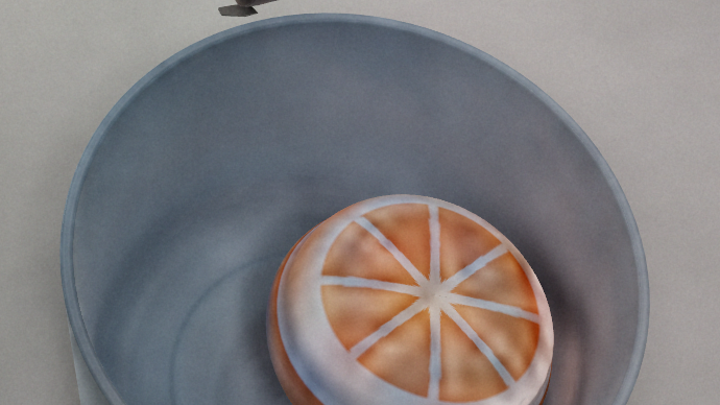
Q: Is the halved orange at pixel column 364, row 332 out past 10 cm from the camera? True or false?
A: True
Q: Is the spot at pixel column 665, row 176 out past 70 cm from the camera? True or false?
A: False
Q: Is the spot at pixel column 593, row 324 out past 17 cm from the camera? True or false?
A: True
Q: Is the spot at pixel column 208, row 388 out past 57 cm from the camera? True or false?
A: False
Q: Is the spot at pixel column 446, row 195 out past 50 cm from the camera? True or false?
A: False
